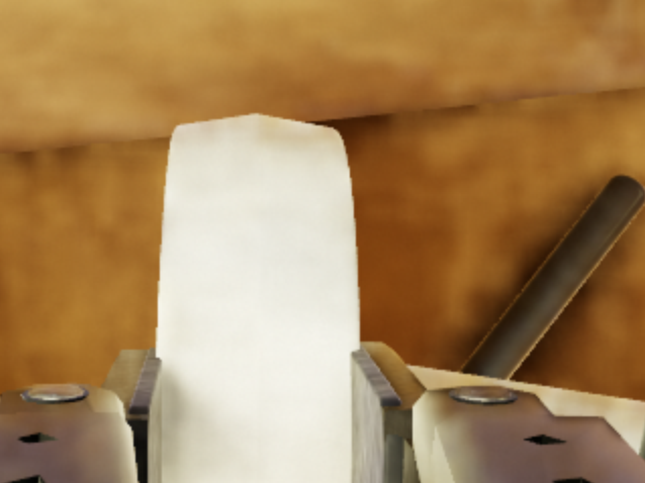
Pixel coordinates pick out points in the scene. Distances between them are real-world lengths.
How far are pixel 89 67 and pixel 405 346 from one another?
11.1cm

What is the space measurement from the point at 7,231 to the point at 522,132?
0.412 feet

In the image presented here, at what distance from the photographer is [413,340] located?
0.894 feet

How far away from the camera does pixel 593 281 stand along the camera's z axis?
0.28 meters

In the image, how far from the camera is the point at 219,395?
0.13 m

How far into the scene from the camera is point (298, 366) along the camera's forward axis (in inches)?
5.22

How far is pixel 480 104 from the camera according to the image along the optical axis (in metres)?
0.28

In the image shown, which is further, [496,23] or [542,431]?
[496,23]

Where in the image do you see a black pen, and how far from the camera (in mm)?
(573,267), 268 mm

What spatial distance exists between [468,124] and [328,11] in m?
0.10

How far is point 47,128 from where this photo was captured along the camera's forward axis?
9.55 inches

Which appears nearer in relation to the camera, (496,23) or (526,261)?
(496,23)

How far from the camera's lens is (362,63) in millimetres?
225

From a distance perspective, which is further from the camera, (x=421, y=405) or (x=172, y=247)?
(x=172, y=247)

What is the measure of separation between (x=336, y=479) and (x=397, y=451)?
1.09 inches

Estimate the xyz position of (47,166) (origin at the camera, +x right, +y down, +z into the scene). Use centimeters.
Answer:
(-6.5, -1.8, 26.5)

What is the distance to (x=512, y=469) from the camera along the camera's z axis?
0.06 meters

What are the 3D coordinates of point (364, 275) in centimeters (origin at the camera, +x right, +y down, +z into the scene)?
(1.0, 0.8, 27.2)
